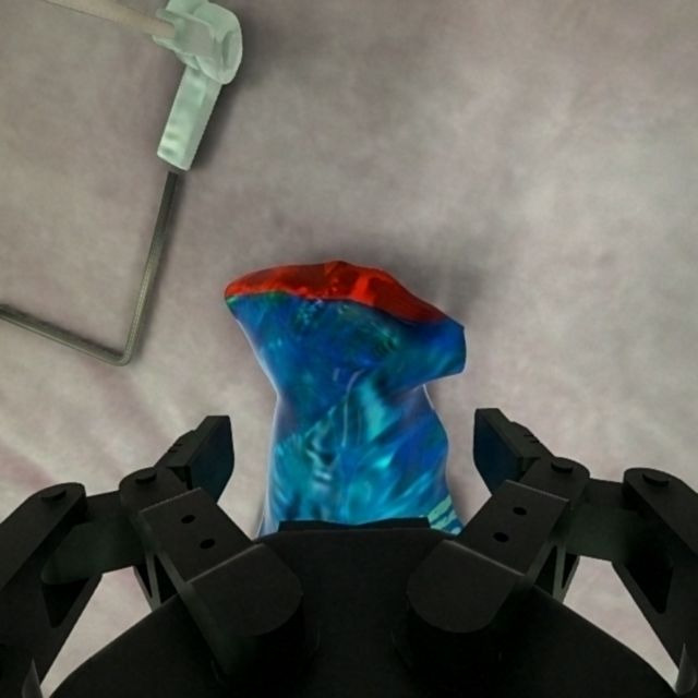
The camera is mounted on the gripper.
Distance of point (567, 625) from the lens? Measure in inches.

2.4

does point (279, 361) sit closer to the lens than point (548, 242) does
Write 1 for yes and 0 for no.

1

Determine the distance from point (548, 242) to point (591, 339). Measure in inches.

2.0

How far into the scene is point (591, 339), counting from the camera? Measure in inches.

7.8

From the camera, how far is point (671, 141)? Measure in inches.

7.0

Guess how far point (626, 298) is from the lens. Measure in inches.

7.6

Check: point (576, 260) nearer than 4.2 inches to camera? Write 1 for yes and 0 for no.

0

